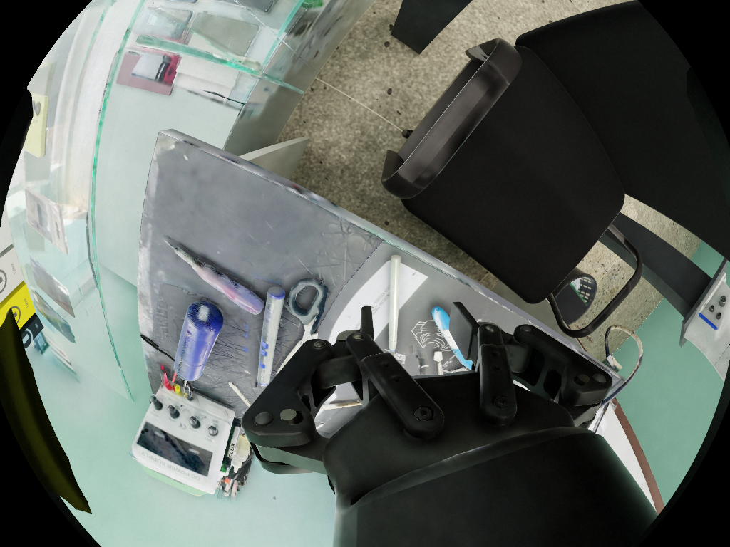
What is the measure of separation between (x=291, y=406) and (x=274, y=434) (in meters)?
0.012

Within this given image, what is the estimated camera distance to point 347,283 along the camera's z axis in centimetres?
23.3

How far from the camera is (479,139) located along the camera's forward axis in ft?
1.380

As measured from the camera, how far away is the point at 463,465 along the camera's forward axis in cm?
3.4

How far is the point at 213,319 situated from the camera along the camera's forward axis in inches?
9.18

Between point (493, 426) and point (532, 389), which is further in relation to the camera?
point (532, 389)

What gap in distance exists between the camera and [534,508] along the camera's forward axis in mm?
21

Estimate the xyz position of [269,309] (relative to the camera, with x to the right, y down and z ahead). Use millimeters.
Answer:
(-87, 33, 230)

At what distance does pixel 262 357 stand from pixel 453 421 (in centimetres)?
24.5

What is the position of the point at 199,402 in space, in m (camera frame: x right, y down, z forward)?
(-0.268, 0.209, 0.340)

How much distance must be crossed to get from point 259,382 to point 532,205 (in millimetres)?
600

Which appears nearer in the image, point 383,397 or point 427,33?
point 383,397

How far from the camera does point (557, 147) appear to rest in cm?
41.3

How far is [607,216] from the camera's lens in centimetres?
48.6

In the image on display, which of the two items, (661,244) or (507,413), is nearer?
(507,413)

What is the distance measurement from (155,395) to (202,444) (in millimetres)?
105

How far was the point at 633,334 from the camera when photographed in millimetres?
453
